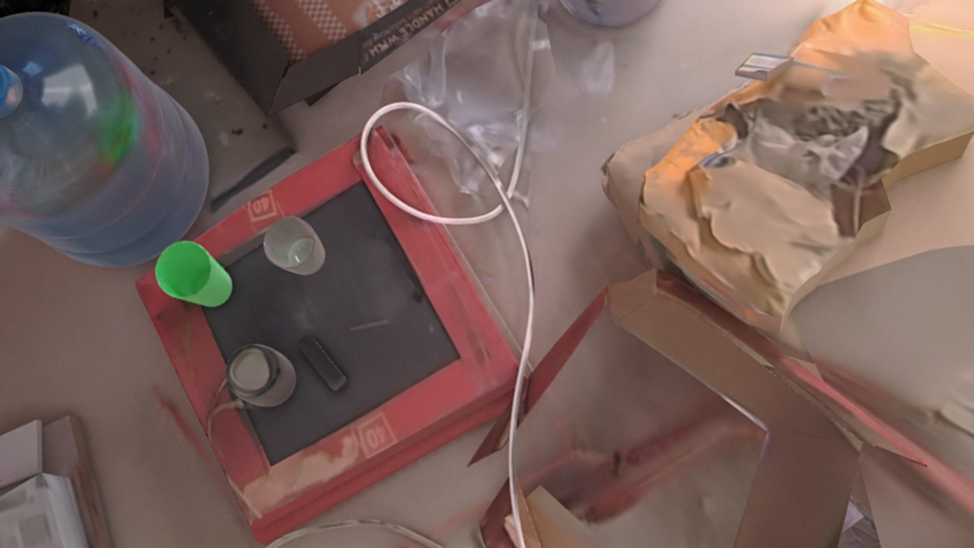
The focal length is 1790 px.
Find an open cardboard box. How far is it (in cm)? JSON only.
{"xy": [265, 55], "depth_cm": 245.9}
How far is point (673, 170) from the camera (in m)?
2.210
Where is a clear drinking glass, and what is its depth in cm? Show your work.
Position in the image: (289, 253)
Endpoints: (271, 262), (315, 233)
Size in the image = √((315 - 271)² + (262 - 233)²) = 53 px
Real size ≈ 6.8 cm
Depth = focal length × real size / size in the image = 1790 × 6.8 / 53 = 229.7 cm
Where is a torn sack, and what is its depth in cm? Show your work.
Position in the image: (841, 117)
Endpoints: (685, 277), (917, 54)
Size in the image = √((917 - 685)² + (277 - 54)²) = 322 px
Real size ≈ 38.8 cm
Depth = focal length × real size / size in the image = 1790 × 38.8 / 322 = 215.7 cm
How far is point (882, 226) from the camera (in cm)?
218.8
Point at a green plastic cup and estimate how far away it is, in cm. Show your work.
Position in the image: (187, 266)
Endpoints: (173, 296), (212, 257)
Size in the image = √((212 - 173)² + (296 - 257)²) = 55 px
Real size ≈ 7.1 cm
Depth = focal length × real size / size in the image = 1790 × 7.1 / 55 = 231.1 cm
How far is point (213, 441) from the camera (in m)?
2.355
